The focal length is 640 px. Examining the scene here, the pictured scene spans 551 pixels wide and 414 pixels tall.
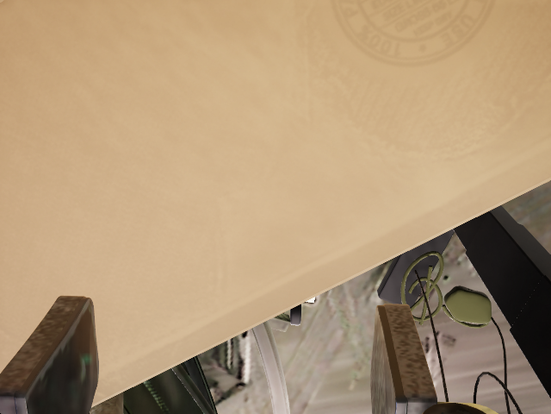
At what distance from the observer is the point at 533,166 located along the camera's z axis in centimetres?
21.5

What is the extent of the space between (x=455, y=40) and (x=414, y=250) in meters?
1.068

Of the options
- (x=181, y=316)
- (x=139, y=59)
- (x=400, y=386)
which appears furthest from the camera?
(x=181, y=316)

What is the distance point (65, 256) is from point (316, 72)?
0.112m

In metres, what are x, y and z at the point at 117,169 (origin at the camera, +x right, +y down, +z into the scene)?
(-0.054, -0.013, 0.220)

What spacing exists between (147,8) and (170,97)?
2.9 cm

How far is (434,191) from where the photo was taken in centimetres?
21.9

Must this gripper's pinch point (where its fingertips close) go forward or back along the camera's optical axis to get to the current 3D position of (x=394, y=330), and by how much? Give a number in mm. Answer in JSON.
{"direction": "back", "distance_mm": 22}

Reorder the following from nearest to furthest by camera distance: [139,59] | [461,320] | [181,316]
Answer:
1. [139,59]
2. [181,316]
3. [461,320]

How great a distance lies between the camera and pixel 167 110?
0.698ft

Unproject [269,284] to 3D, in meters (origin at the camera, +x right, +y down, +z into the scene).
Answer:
(-0.002, 0.028, 0.234)

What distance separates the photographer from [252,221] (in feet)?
0.739

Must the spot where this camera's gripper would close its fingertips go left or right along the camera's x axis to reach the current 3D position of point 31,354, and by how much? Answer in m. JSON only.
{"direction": "left", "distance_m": 0.034}

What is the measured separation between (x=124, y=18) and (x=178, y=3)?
0.059 feet

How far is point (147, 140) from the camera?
0.710 ft

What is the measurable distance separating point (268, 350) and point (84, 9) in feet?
2.211

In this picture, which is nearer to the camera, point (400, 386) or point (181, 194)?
point (400, 386)

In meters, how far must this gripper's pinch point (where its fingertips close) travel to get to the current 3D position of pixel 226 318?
0.095

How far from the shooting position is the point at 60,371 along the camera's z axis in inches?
4.66

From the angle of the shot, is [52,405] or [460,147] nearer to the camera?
[52,405]

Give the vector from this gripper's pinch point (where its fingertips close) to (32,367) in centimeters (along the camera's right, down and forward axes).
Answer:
(-3.2, 0.2, -3.6)

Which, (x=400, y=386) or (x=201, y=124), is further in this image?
(x=201, y=124)

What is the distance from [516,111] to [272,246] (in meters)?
0.094

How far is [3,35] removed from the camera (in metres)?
0.206

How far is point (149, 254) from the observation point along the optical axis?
0.758ft

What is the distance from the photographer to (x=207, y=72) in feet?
0.682

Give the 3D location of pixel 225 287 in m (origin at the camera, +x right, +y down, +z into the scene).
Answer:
(-0.018, 0.030, 0.235)
